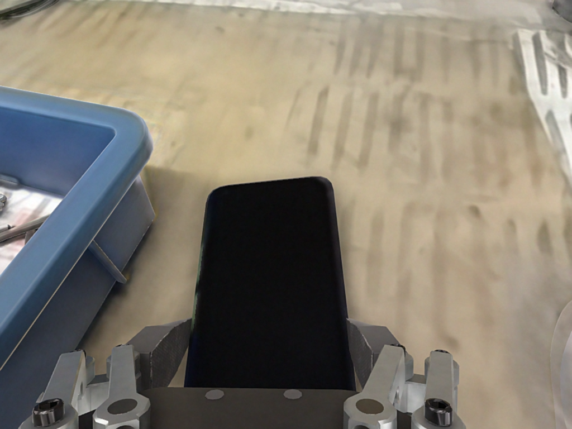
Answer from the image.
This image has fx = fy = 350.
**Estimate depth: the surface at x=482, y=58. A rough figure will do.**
32 centimeters or so.

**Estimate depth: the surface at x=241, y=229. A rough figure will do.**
20 centimeters or so.

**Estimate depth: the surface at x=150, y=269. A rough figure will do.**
21 centimeters or so.

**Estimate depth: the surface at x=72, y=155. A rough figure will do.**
20 centimeters or so.

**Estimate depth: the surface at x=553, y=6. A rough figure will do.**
36 centimeters or so.

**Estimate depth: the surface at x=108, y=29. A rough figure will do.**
34 centimeters or so.

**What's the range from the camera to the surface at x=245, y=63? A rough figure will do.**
Its depth is about 31 centimeters.

